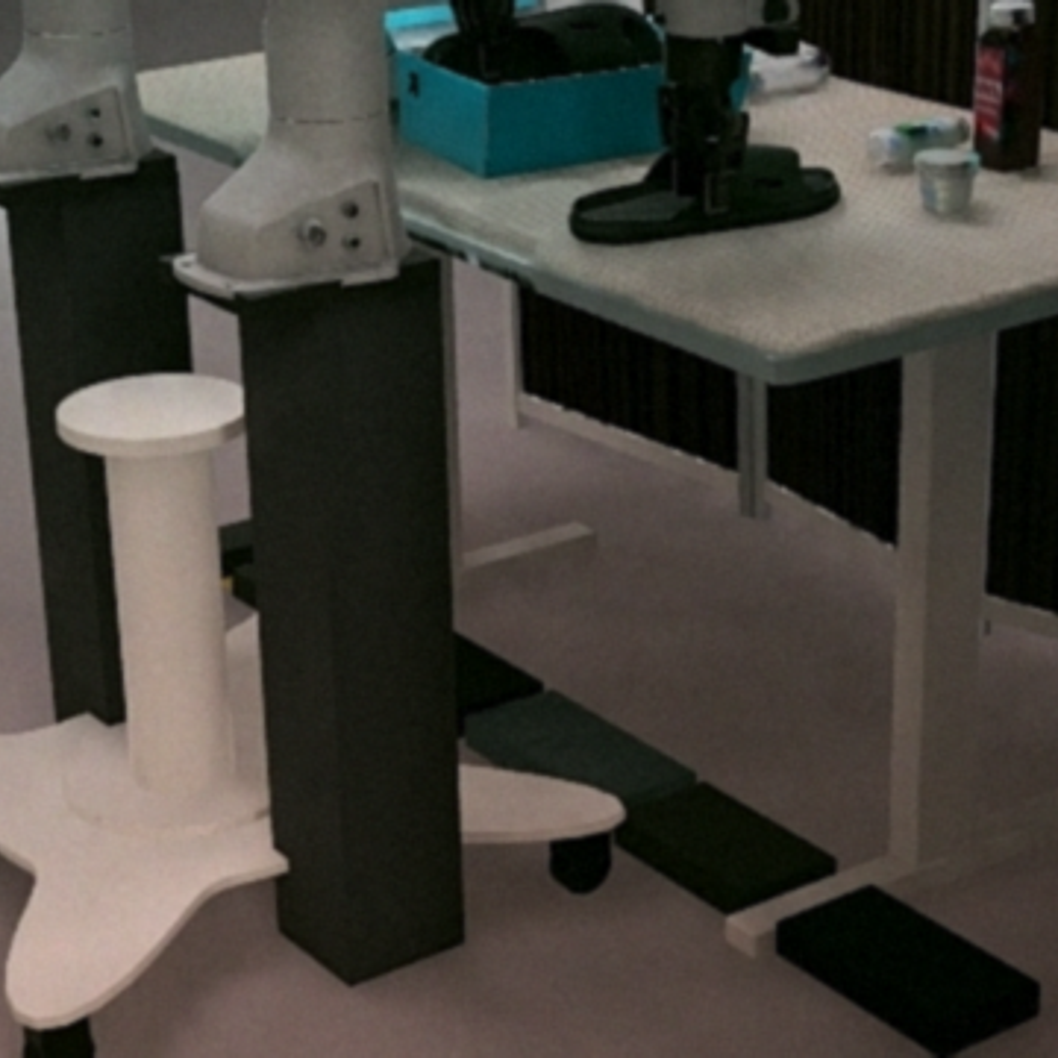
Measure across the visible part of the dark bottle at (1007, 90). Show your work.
Real size ≈ 14.8 cm
Edges: (1004, 173), (1011, 27)
Apparent size = √((1011 - 1004)² + (173 - 27)²) = 146 px
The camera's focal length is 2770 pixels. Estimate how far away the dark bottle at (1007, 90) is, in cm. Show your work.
Depth = focal length × real size / apparent size = 2770 × 14.8 / 146 = 280.8 cm
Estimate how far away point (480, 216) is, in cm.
275.9
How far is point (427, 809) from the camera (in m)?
2.766
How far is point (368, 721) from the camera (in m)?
2.688
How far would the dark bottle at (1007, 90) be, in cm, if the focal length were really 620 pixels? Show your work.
Depth = focal length × real size / apparent size = 620 × 14.8 / 146 = 62.8 cm
